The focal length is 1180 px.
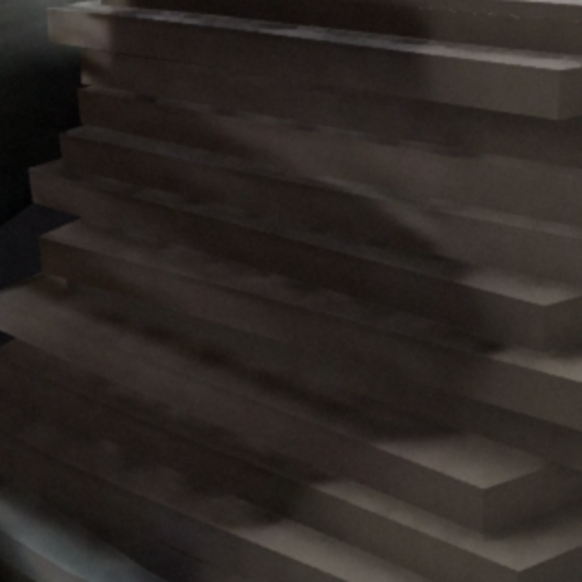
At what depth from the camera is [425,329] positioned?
18.9 centimetres

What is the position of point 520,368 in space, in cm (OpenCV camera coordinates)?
(3.3, 1.1, 17.6)

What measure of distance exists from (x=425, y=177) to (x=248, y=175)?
0.035 meters

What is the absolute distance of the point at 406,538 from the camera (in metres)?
0.182

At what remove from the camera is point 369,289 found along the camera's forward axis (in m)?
0.197

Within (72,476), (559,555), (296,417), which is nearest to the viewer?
(559,555)

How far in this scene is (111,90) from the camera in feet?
0.810

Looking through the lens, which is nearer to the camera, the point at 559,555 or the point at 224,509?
the point at 559,555

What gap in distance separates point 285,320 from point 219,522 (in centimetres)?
3.5

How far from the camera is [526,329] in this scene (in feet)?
0.589

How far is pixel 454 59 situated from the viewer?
188 millimetres

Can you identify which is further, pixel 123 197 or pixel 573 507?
pixel 123 197

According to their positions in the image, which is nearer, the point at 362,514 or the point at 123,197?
the point at 362,514

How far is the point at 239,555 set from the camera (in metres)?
0.195

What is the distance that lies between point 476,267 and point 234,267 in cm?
4.7

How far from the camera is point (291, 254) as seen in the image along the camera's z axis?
0.679ft

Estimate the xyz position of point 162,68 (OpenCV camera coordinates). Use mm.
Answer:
(-26, -45, 235)

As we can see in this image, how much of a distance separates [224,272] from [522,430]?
0.061m

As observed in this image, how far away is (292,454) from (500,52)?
7.4 cm

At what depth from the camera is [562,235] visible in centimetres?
18.1

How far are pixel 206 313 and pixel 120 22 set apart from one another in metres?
0.068

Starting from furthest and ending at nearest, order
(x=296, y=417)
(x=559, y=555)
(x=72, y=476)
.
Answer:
(x=72, y=476), (x=296, y=417), (x=559, y=555)

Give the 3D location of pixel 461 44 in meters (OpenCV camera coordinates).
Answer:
(0.029, -0.041, 0.198)
